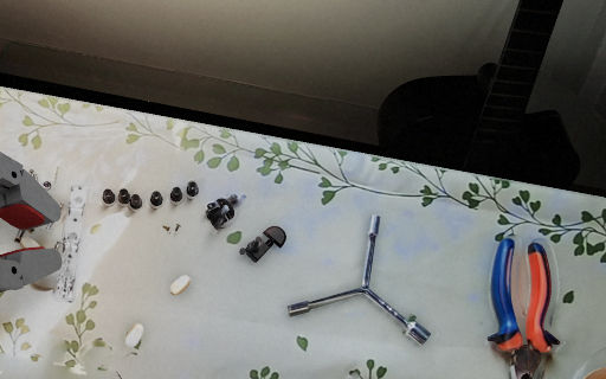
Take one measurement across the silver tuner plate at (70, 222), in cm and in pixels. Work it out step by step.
True span ~ 10.1 cm
Edges: (63, 298), (79, 186)
Span in the image = sqrt((79 - 63)**2 + (298 - 186)**2) = 113 px
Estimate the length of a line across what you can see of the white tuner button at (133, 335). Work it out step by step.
True span ~ 2.1 cm
Edges: (128, 346), (139, 324)
Span in the image = sqrt((139 - 128)**2 + (346 - 324)**2) = 25 px
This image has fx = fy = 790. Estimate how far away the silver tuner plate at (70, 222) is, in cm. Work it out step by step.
Distance from the camera = focal length * true span / span in the image = 790 * 10.1 / 113 = 70.6 cm
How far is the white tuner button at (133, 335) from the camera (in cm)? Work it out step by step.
Distance from the camera = focal length * true span / span in the image = 790 * 2.1 / 25 = 66.4 cm
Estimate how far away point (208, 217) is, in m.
0.716
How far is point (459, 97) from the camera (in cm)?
103.7
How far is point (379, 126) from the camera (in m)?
1.101
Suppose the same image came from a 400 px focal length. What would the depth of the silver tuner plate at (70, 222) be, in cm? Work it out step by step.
Distance from the camera = focal length * true span / span in the image = 400 * 10.1 / 113 = 35.8 cm
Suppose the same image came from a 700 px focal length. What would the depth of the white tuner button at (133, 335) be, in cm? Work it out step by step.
Distance from the camera = focal length * true span / span in the image = 700 * 2.1 / 25 = 58.8 cm
